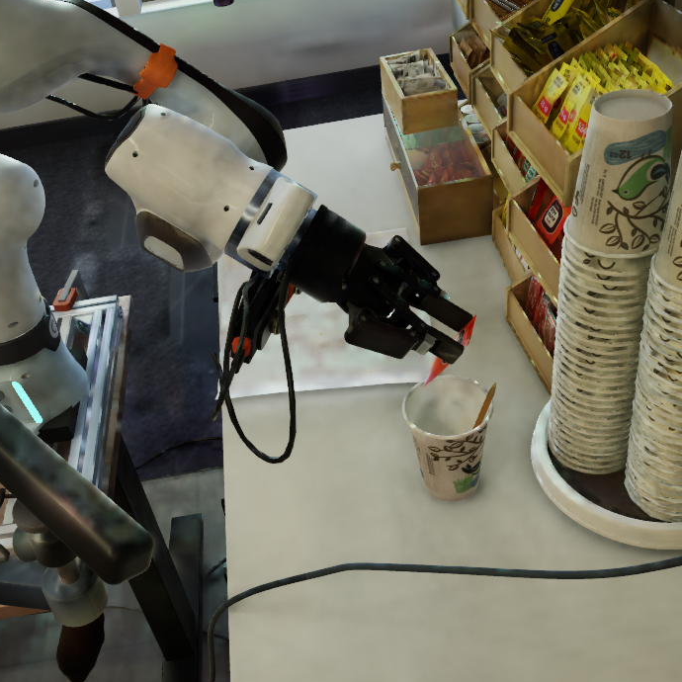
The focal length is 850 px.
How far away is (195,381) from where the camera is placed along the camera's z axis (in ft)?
7.94

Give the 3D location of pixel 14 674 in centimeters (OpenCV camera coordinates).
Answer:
(-68.3, 69.8, 176.6)

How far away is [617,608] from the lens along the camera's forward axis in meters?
0.79

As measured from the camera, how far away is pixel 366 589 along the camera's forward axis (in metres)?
0.83

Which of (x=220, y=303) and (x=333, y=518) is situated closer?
(x=333, y=518)

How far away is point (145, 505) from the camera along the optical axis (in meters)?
1.43

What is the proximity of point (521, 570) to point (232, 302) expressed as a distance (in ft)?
2.19

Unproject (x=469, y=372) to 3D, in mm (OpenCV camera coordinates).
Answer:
(158, 38, 1050)

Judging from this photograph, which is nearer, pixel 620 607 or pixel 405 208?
pixel 620 607

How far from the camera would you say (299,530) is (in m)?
0.89

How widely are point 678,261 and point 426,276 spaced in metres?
0.23

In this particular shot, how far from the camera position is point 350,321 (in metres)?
0.74

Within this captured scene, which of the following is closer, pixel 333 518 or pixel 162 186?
pixel 162 186

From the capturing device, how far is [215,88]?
81.7cm

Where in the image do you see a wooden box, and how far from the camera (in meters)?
(458, 151), 1.277 meters

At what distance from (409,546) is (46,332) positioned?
0.57 meters

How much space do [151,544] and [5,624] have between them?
158.7cm

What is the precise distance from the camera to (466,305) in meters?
1.15

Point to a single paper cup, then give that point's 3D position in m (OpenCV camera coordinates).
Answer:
(458, 396), at (0.121, 0.058, 0.891)
